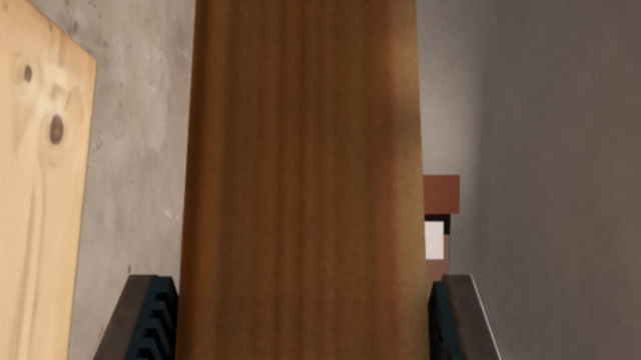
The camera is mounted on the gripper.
### Let me know the depth of point x=131, y=249.
174 cm.

### Which has the larger distance to the camera, point x=283, y=84 or point x=45, y=236?
Point x=45, y=236.

### How far is point x=131, y=249 from point x=365, y=62?
180 cm.

